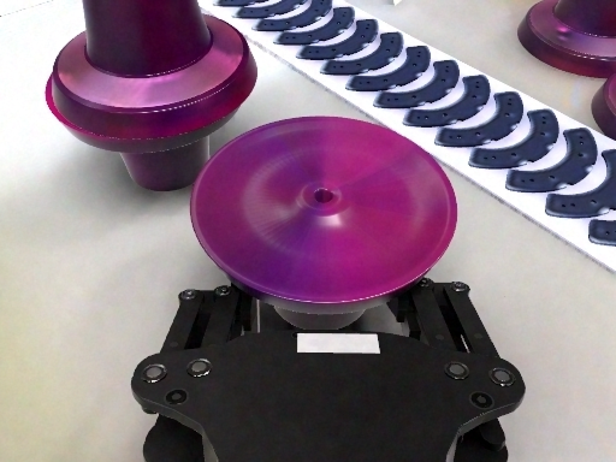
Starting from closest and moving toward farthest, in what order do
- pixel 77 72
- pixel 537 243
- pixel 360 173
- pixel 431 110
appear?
pixel 360 173 → pixel 77 72 → pixel 537 243 → pixel 431 110

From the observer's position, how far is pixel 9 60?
32.8 cm

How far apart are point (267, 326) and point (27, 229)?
0.111 meters

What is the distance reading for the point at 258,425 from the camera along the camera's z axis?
0.402ft

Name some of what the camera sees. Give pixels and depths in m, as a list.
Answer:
- white backing strip [579, 232]: 0.235 m

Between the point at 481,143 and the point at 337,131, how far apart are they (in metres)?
0.100

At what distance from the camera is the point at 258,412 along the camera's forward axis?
0.126 m

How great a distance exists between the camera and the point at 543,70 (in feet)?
1.047

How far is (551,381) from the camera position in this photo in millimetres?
193

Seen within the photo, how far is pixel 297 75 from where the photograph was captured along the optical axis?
0.317m

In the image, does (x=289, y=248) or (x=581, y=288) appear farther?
(x=581, y=288)

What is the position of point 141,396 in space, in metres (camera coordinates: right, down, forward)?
(-0.037, 0.036, 0.129)

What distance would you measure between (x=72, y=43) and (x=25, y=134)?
7.6 cm

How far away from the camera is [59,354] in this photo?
0.660 ft

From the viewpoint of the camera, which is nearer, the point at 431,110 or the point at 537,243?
the point at 537,243

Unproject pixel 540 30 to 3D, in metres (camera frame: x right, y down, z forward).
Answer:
(0.129, -0.111, 0.326)

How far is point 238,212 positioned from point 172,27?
74mm

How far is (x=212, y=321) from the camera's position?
16.5 centimetres
